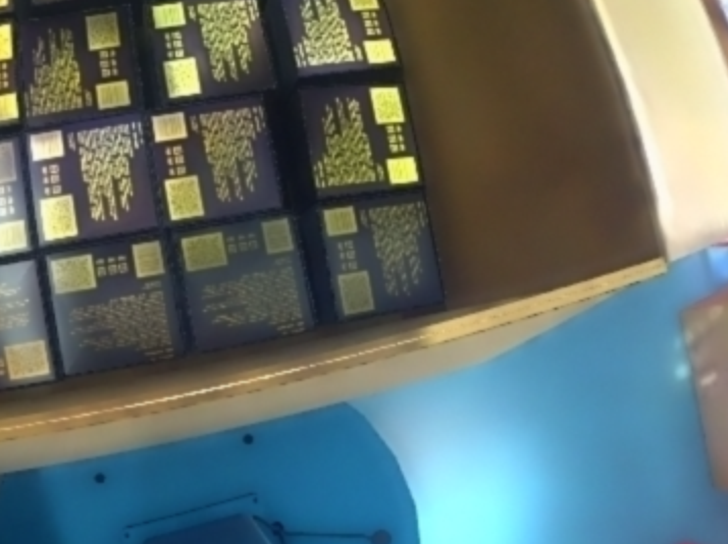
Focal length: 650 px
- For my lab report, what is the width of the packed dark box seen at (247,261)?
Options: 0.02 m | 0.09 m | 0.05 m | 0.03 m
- 0.09 m
